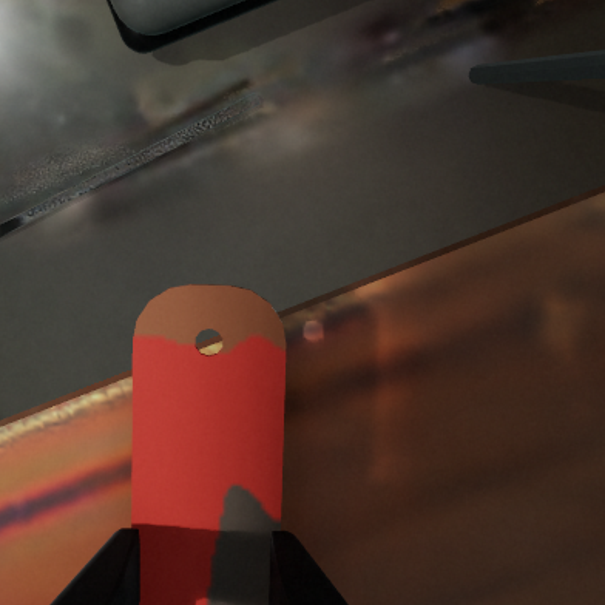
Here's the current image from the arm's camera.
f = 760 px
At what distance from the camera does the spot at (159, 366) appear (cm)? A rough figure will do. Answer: Close to 10 centimetres.
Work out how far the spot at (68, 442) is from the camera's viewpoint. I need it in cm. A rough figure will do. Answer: 13 centimetres or so.
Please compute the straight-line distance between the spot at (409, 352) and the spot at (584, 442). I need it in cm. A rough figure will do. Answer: Looks like 4 centimetres.
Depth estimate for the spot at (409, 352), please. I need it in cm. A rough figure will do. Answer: Looks like 14 centimetres.
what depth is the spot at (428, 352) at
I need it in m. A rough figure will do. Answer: Maybe 0.14 metres.
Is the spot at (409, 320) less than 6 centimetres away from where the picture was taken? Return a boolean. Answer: False
